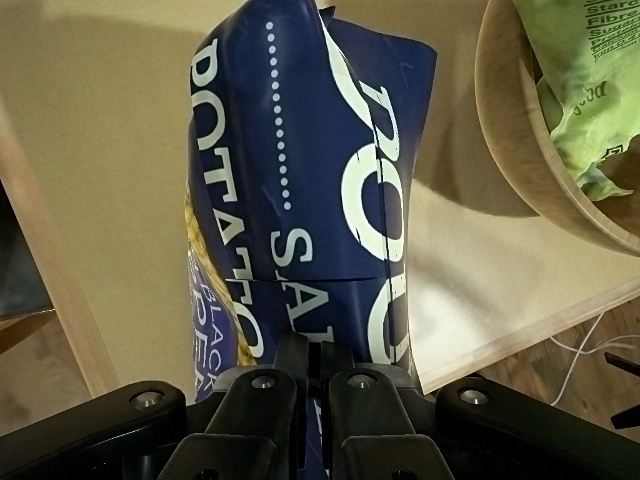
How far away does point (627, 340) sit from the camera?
139.4 centimetres

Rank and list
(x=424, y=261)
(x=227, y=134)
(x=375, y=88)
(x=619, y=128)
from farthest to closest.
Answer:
(x=424, y=261)
(x=619, y=128)
(x=375, y=88)
(x=227, y=134)

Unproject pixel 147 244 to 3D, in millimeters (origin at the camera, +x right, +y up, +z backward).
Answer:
(-133, -3, -326)

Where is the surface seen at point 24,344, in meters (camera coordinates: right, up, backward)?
(-0.705, -0.248, -1.012)

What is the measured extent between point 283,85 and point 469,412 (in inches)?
3.20

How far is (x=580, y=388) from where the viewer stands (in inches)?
53.69

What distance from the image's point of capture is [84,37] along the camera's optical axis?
310 millimetres

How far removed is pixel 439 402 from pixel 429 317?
32.5 centimetres

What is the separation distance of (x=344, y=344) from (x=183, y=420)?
4.1 cm

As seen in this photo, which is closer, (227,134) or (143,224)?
(227,134)

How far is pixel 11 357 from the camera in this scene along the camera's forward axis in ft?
3.306

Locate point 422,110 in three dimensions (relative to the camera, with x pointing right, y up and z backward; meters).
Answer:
(0.048, 0.061, -0.201)

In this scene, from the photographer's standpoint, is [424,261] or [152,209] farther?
[424,261]

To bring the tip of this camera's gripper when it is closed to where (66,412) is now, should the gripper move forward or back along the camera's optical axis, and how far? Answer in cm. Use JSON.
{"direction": "back", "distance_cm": 5.6}

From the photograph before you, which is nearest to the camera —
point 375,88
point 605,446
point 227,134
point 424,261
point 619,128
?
point 605,446

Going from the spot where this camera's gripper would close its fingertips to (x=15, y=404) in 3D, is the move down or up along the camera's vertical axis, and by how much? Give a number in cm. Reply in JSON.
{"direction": "down", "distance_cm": 36.2}

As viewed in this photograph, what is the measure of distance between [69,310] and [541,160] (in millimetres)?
342

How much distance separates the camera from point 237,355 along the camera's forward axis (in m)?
0.213

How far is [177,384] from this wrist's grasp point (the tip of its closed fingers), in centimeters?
25.5

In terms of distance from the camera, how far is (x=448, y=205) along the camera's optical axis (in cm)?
38.1

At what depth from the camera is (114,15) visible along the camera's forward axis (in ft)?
1.030

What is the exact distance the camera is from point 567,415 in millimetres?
65

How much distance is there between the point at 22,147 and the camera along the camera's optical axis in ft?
0.999

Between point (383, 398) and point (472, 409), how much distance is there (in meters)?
0.014

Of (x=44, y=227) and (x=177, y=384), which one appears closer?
(x=44, y=227)

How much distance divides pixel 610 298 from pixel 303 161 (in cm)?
44.4

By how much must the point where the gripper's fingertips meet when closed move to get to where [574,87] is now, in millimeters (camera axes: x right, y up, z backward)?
(143, 117, -115)
